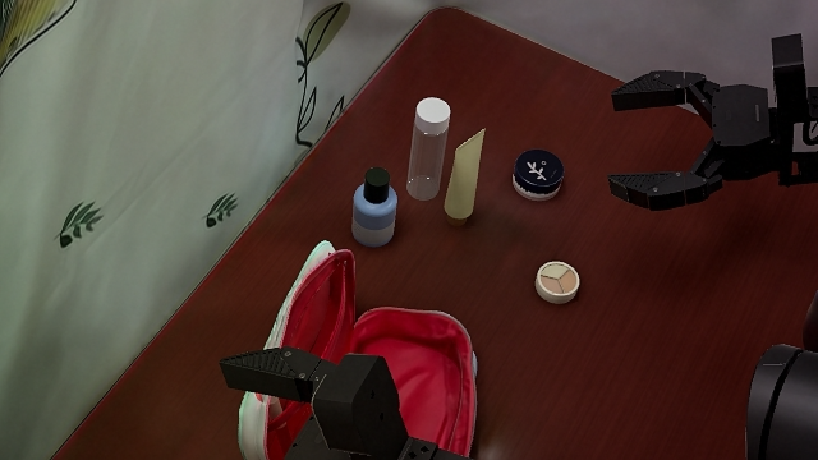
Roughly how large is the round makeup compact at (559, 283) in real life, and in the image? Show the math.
Physical span ≈ 4.6 cm
Opposite edges: (535, 283), (578, 283)
Apparent span = 578 - 535 = 43 px
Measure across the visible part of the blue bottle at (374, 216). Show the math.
Physical span ≈ 4.4 cm
Opposite edges: (352, 214), (394, 218)
Apparent span = sqrt((394 - 352)^2 + (218 - 214)^2) = 42 px
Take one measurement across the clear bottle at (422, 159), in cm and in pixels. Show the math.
Physical span ≈ 3.7 cm
Opposite edges: (409, 158), (443, 163)
Apparent span = sqrt((443 - 409)^2 + (163 - 158)^2) = 34 px
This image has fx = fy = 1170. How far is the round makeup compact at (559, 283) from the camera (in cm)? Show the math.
Distance from the camera = focal length * physical span / apparent span = 1170 * 4.6 / 43 = 125.2 cm
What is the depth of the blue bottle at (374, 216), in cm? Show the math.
Distance from the camera = focal length * physical span / apparent span = 1170 * 4.4 / 42 = 122.6 cm
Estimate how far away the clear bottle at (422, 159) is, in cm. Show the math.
Distance from the camera = focal length * physical span / apparent span = 1170 * 3.7 / 34 = 127.3 cm
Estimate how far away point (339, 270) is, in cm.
114.5
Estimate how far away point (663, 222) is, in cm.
130.9
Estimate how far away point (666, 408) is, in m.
1.166
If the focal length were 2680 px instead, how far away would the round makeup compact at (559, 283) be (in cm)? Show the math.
Distance from the camera = focal length * physical span / apparent span = 2680 * 4.6 / 43 = 286.7 cm
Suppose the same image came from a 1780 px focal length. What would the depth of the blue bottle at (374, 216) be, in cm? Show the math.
Distance from the camera = focal length * physical span / apparent span = 1780 * 4.4 / 42 = 186.5 cm
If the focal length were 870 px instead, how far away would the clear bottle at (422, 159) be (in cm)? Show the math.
Distance from the camera = focal length * physical span / apparent span = 870 * 3.7 / 34 = 94.7 cm
